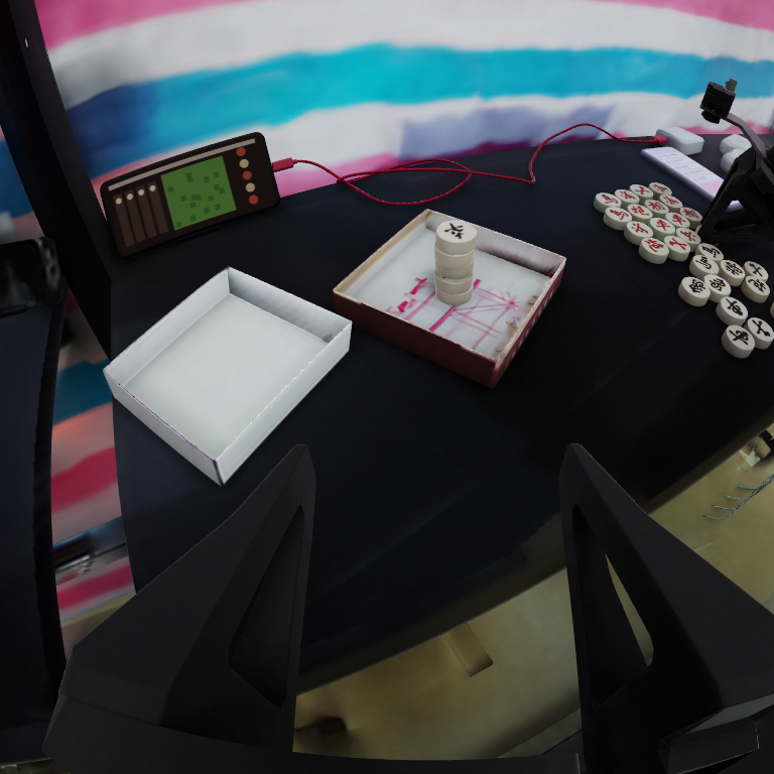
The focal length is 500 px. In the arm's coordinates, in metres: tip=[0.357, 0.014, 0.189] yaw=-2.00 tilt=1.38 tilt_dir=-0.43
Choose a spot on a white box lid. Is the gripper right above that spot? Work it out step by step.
White box lid: at (249, 333)
Going straight down, the gripper lands at: (429, 593)
Gap right in the image ≈ -0.124 m
Gap up in the image ≈ 0.171 m
Image right, in the arm's axes = (cos(yaw), sin(yaw)) = (cos(-2.00), sin(-2.00)) = (-0.416, -0.909)
Image up, in the arm's axes = (-sin(yaw), cos(yaw)) = (0.909, -0.416)
Move = gap right × image right + gap up × image up = -0.124 × (-0.416, -0.909) + 0.171 × (0.909, -0.416) = (0.207, 0.042) m
Target = tip + move = (0.357, 0.014) + (0.207, 0.042) = (0.564, 0.056) m
Distance to move = √(0.207² + 0.042²) = 0.211 m
Lined up (within 0.02 m)? 0.211 ≥ 0.02, so no
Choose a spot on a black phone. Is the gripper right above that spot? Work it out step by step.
Black phone: at (131, 198)
Going straight down, the gripper lands at: (429, 593)
Gap right in the image ≈ -0.272 m
Gap up in the image ≈ 0.306 m
Image right, in the arm's axes = (cos(yaw), sin(yaw)) = (cos(-2.00), sin(-2.00)) = (-0.416, -0.909)
Image up, in the arm's axes = (-sin(yaw), cos(yaw)) = (0.909, -0.416)
Move = gap right × image right + gap up × image up = -0.272 × (-0.416, -0.909) + 0.306 × (0.909, -0.416) = (0.391, 0.120) m
Target = tip + move = (0.357, 0.014) + (0.391, 0.120) = (0.748, 0.134) m
Distance to move = √(0.391² + 0.120²) = 0.409 m
Lined up (within 0.02 m)? 0.409 ≥ 0.02, so no
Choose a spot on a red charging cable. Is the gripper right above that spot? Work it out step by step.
Red charging cable: at (339, 180)
Going straight down, the gripper lands at: (429, 593)
Gap right in the image ≈ -0.085 m
Gap up in the image ≈ 0.364 m
Image right, in the arm's axes = (cos(yaw), sin(yaw)) = (cos(-2.00), sin(-2.00)) = (-0.416, -0.909)
Image up, in the arm's axes = (-sin(yaw), cos(yaw)) = (0.909, -0.416)
Move = gap right × image right + gap up × image up = -0.085 × (-0.416, -0.909) + 0.364 × (0.909, -0.416) = (0.366, -0.074) m
Target = tip + move = (0.357, 0.014) + (0.366, -0.074) = (0.723, -0.060) m
Distance to move = √(0.366² + (-0.074)²) = 0.373 m
Lined up (within 0.02 m)? 0.373 ≥ 0.02, so no
